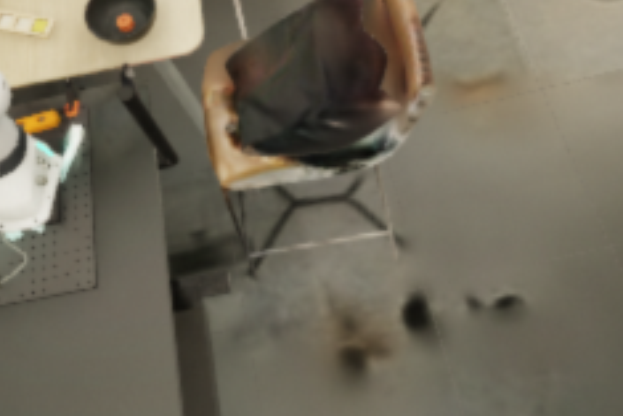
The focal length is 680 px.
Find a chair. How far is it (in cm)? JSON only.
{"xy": [388, 14], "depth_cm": 160.1}
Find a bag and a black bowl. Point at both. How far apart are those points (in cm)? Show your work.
Bag: at (311, 94), depth ≈ 153.9 cm
Black bowl: at (141, 1), depth ≈ 162.7 cm
Difference across the image ≈ 45.8 cm
Depth difference = 162.7 - 153.9 = 8.8 cm
Straight-line distance = sqrt(difference across the image^2 + depth difference^2) = sqrt(45.8^2 + 8.8^2) = 46.6 cm
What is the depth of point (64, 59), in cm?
161.2
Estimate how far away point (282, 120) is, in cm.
159.4
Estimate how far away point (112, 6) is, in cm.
163.6
